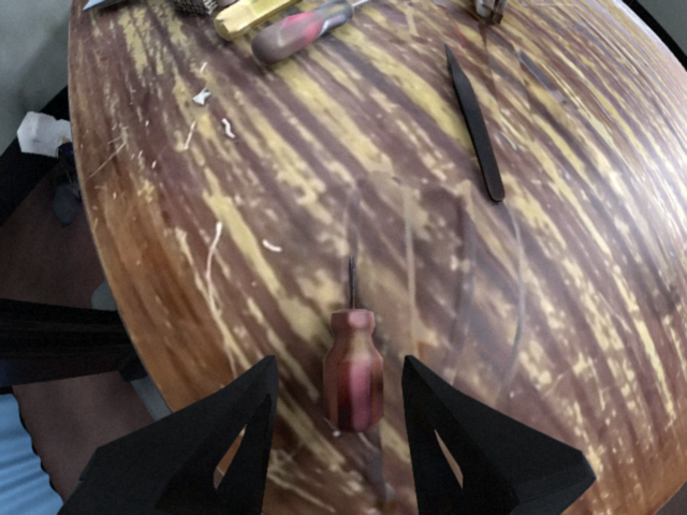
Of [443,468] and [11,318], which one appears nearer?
[443,468]

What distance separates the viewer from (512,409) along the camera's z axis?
121 mm

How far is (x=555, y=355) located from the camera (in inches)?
4.94

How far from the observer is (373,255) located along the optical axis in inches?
5.38

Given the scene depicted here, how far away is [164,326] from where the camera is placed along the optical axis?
13.1 cm

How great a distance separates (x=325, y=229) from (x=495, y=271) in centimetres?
8.2

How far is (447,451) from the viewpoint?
118mm

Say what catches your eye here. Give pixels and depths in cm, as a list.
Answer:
- stubby red screwdriver (359, 358): 10.8 cm
- black tweezers (466, 108): 14.6 cm

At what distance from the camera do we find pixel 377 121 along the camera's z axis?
0.493 ft

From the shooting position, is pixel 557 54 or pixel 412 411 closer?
pixel 412 411

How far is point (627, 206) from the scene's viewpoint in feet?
0.462

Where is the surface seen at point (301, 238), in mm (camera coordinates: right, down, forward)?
(-19, -8, 138)

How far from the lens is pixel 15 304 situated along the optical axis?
0.901ft

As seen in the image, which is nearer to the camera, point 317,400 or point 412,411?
point 412,411

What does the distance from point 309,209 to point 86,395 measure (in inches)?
50.48

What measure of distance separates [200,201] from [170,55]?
13.2 cm

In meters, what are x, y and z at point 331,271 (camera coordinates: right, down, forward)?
(-0.005, 0.006, 0.135)

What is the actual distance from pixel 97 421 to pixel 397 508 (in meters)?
1.261
